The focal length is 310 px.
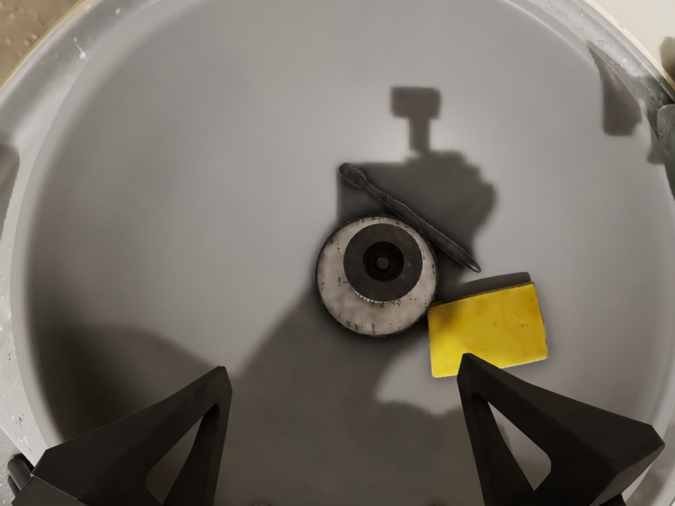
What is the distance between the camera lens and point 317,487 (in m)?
0.219

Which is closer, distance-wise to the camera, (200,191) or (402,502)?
(402,502)

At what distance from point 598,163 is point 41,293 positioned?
46.2 centimetres

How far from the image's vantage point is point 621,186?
19.3 centimetres

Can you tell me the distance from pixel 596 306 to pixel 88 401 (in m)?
0.425

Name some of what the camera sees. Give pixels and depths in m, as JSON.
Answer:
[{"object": "dark grey toothbrush", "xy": [447, 246], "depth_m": 0.319}, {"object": "yellow sponge", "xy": [517, 324], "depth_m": 0.259}]

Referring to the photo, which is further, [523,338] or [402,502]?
[523,338]

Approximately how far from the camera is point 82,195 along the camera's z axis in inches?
7.29

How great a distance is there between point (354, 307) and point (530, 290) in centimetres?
18.0

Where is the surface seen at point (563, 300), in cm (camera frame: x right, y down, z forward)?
(22.3, 4.7, 25.3)

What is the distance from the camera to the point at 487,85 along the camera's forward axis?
25.6 centimetres

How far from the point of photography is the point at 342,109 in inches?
12.16

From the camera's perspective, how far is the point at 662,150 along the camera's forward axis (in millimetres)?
151

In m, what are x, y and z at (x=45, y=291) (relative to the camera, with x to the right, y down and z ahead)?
(-0.206, 0.027, 0.154)

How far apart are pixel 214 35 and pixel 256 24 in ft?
0.126

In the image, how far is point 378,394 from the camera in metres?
0.296

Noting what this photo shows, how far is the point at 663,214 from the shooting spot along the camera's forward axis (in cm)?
15.6
